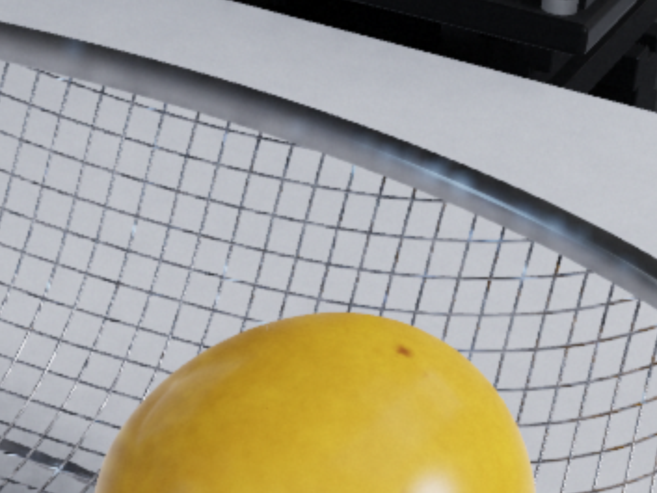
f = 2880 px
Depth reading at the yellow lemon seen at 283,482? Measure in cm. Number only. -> 39.5
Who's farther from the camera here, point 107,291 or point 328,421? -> point 107,291
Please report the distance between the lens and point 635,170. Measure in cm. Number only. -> 65.7
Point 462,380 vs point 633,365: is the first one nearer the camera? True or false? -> True.
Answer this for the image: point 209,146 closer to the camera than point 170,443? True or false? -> False.
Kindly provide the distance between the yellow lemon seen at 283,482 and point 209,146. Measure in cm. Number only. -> 25.6
